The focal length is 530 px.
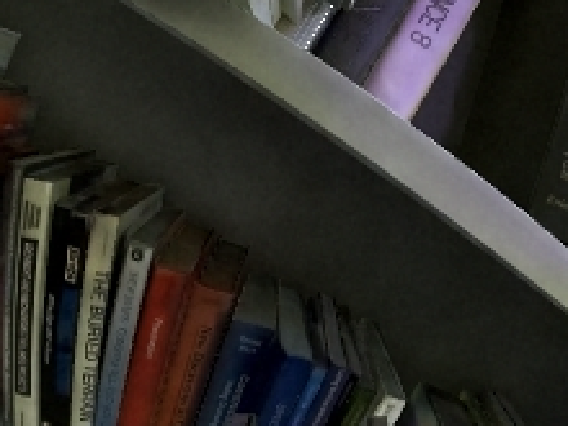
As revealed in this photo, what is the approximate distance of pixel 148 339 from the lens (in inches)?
15.34

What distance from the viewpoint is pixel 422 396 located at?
0.501 meters

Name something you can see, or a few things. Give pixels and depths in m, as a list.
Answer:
- dark booklet (16, 184): 0.363 m

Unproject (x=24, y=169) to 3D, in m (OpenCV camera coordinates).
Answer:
(-0.194, -0.036, 0.361)

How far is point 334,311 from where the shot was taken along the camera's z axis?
50.5cm

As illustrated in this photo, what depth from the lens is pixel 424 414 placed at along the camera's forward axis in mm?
474

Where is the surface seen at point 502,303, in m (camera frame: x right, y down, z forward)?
(0.240, 0.098, 0.539)

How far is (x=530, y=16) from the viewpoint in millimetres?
367

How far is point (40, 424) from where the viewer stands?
40.9cm

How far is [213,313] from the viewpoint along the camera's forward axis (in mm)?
383

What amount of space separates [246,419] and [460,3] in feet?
1.020

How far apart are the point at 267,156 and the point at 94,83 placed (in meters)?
0.203

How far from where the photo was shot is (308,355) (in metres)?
0.371

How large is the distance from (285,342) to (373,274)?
0.191 metres

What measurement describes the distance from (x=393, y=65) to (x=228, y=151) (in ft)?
0.756
